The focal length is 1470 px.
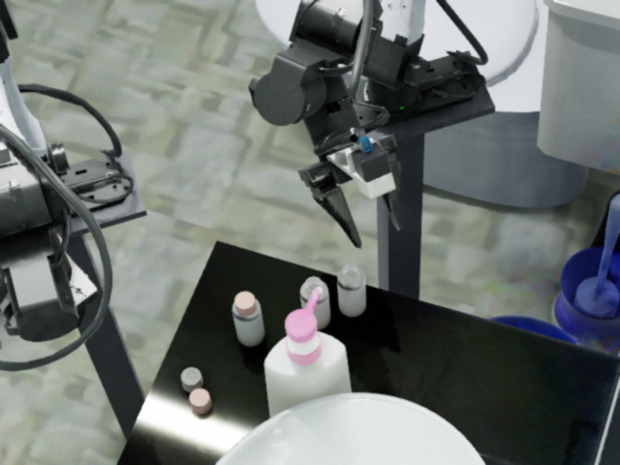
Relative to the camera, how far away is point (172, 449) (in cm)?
166.7

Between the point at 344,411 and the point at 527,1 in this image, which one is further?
the point at 527,1

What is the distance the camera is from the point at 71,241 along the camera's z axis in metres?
1.87

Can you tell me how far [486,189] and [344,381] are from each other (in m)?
1.14

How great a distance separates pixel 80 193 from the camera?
71.82 inches

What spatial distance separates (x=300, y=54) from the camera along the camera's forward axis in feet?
4.96

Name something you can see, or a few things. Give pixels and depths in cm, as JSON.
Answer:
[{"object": "translucent bottle", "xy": [246, 331], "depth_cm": 168.7}, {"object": "pink cap", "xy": [243, 309], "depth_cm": 164.8}, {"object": "white pump bottle", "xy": [320, 362], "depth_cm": 150.1}, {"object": "grey cap", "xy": [194, 382], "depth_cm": 168.4}]

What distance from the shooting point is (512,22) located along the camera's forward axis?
2.38 m

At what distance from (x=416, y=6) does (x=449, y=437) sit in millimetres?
516

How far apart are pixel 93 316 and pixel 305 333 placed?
0.67 metres

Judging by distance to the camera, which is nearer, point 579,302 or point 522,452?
point 522,452

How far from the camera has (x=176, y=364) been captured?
171.8 centimetres

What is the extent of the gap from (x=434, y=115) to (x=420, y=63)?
132 mm

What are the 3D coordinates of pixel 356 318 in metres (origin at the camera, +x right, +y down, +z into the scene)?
(0.055, 0.101, 1.736)

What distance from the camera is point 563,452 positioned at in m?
1.64

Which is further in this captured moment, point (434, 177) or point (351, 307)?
point (434, 177)

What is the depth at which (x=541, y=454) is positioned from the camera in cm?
164.2

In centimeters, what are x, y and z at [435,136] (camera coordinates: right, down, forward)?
(21.7, -16.7, 255.1)
